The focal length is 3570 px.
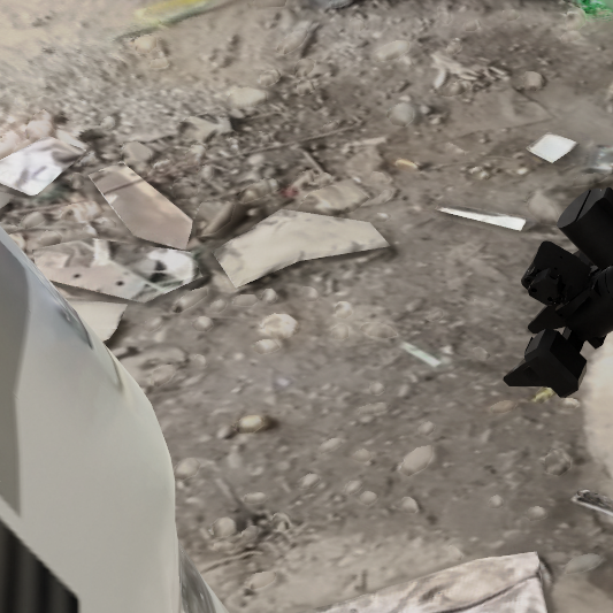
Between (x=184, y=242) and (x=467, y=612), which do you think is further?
(x=184, y=242)

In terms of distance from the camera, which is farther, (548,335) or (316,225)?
(316,225)

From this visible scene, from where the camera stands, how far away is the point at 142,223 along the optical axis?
4589 mm

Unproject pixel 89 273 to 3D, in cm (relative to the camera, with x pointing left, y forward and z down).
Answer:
(27.6, 452.0, -4.2)

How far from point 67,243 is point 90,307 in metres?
0.17

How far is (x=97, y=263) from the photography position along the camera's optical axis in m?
4.53

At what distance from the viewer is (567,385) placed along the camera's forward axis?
11.740ft

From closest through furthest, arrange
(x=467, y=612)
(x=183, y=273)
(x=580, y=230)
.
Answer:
(x=580, y=230)
(x=467, y=612)
(x=183, y=273)

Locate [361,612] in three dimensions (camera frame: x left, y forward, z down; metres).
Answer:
(-0.060, 3.902, 0.333)

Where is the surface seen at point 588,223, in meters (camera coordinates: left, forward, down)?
(-0.278, 3.536, -0.082)

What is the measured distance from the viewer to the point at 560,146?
4.60 meters

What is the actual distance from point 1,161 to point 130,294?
367 millimetres

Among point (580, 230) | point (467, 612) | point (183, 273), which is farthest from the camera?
point (183, 273)

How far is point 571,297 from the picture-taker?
3.60 metres

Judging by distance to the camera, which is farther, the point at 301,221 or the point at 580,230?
the point at 301,221

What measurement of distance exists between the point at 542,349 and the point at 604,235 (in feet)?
0.43

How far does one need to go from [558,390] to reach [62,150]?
4.338 ft

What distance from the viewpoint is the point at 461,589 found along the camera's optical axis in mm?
3902

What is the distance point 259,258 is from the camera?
4.49 metres

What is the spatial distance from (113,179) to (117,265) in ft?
0.63

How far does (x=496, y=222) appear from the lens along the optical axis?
14.728ft

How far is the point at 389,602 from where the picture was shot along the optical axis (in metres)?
3.91

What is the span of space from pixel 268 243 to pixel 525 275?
0.94 m
